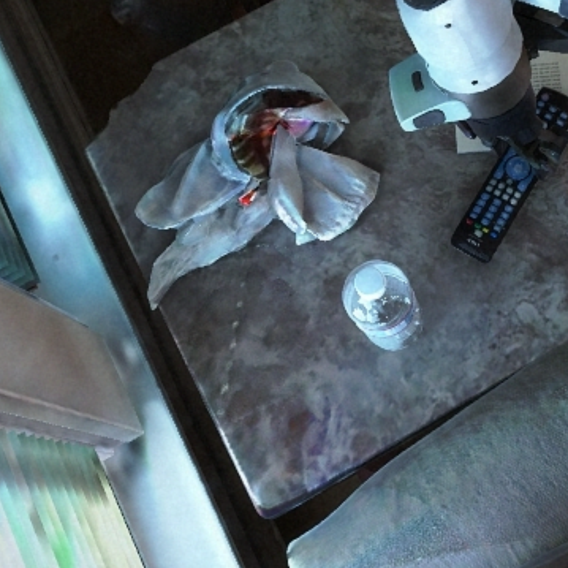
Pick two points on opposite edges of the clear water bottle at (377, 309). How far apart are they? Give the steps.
Real size: about 6.3 cm
Edge pixels: (359, 327), (409, 281)
Size in the image = sqrt((409 - 359)^2 + (327 - 281)^2) = 68 px
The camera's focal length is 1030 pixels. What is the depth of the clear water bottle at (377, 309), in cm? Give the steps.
Depth = focal length * real size / size in the image = 1030 * 6.3 / 68 = 95.4 cm
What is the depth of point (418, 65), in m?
0.944
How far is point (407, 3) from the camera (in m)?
0.811
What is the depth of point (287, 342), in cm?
110.9
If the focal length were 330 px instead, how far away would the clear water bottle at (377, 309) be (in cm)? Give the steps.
Depth = focal length * real size / size in the image = 330 * 6.3 / 68 = 30.6 cm
